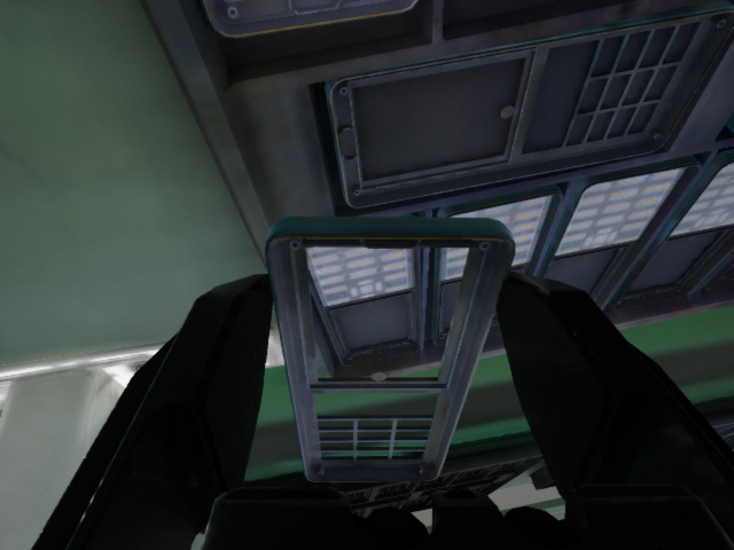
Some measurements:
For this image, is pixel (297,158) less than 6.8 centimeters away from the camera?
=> No.
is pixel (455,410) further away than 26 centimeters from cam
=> No.
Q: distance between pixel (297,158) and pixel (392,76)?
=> 4.0 centimeters.
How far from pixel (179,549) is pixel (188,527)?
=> 0.4 centimeters.
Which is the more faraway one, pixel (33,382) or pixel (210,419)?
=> Pixel (33,382).
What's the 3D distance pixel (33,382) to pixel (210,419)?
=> 24.7 centimeters.
